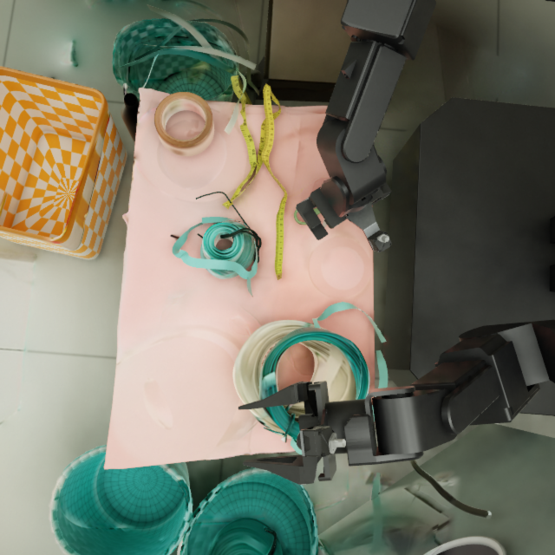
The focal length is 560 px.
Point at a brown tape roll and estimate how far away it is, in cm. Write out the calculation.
Pixel: (179, 147)
Opposite edges: (184, 91), (184, 155)
Size in pixels = 155 − 91 = 64 px
Physical size ≈ 11.0 cm
Depth = focal length × physical size / size in pixels = 560 × 11.0 / 64 = 96.2 cm
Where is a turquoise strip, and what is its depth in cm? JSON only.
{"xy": [212, 262], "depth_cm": 92.0}
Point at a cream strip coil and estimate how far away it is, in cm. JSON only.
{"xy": [251, 362], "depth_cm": 89.7}
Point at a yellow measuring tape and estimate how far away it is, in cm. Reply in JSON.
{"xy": [269, 142], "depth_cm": 101.7}
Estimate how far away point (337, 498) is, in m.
1.234
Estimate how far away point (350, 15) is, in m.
0.701
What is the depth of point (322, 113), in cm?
104.8
